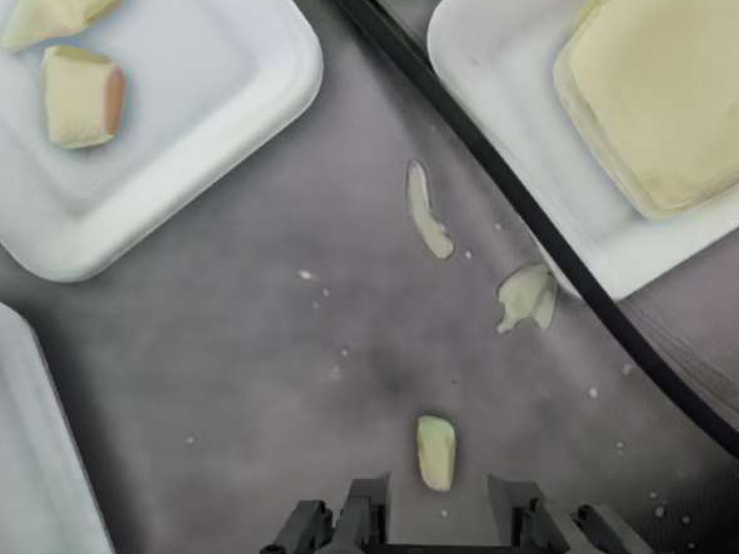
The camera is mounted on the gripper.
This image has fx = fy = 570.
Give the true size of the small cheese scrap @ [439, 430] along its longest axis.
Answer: around 3.5cm
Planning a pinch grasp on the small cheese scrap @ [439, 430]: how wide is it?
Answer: around 1.7cm
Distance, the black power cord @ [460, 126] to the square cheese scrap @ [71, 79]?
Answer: around 15.6cm
